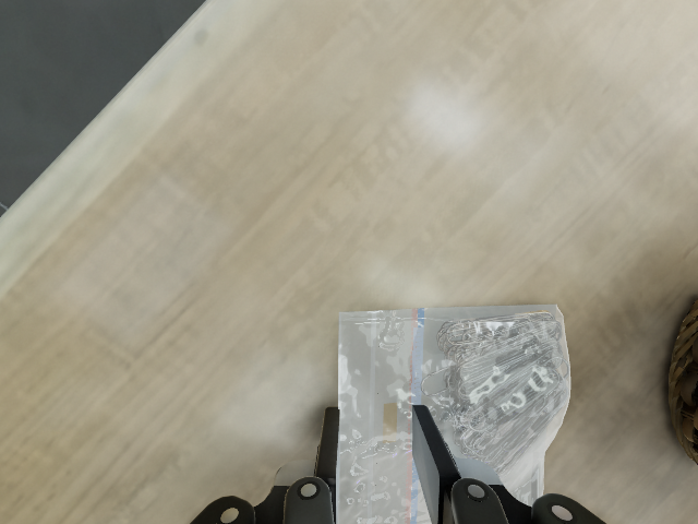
Prompt: which direction should the robot hand go, and how much, to face the spot at x=533, y=36 straight on
Measure in mm.
Response: 63 to the right / 160 up

Prompt: which direction should the robot hand go, and how much, to face the spot at x=450, y=215 straight on
Measure in mm.
Response: 31 to the right / 89 up

Prompt: which direction should the robot hand go, and how much, to face the spot at x=542, y=57 straight on
Measure in mm.
Response: 67 to the right / 152 up

